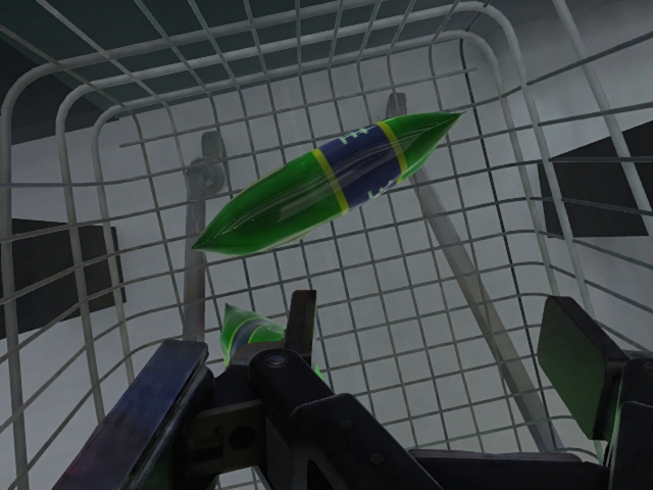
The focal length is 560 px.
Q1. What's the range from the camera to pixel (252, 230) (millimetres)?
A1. about 326 millimeters

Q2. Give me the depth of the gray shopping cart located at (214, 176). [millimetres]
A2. about 722 millimeters

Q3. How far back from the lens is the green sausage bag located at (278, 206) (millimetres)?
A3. about 325 millimeters

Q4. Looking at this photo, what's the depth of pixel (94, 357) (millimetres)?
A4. about 370 millimeters

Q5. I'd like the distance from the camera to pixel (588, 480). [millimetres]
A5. about 89 millimeters

